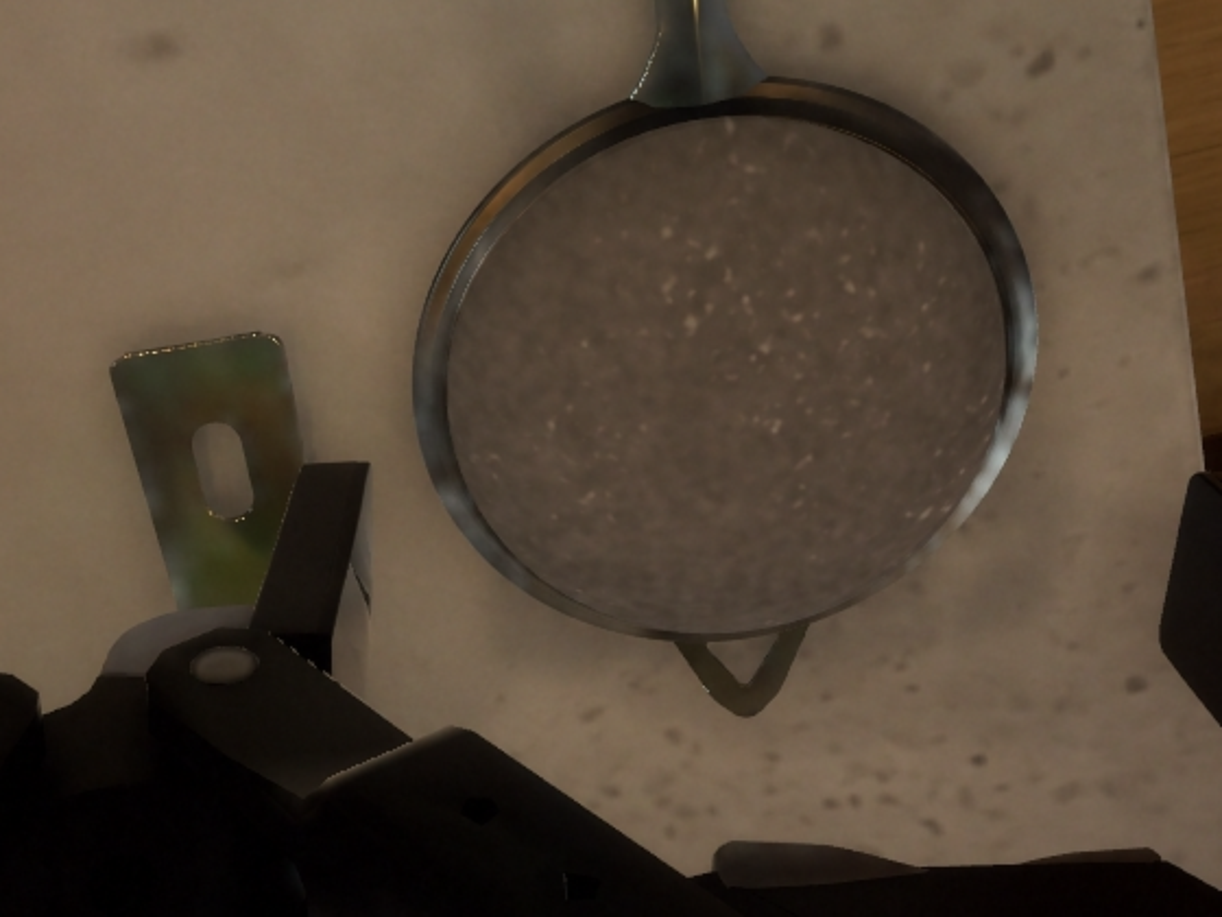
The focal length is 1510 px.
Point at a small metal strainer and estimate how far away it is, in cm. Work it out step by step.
Position in the image: (760, 459)
Endpoints: (589, 623), (859, 94)
Apparent size = sqrt((859 - 589)^2 + (623 - 94)^2) = 594 px
Actual size: about 7.3 cm
Distance = focal length * actual size / apparent size = 1510 * 7.3 / 594 = 18.6 cm
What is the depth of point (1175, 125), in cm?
110.3
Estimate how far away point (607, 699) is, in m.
0.21
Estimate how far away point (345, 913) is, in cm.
9.5
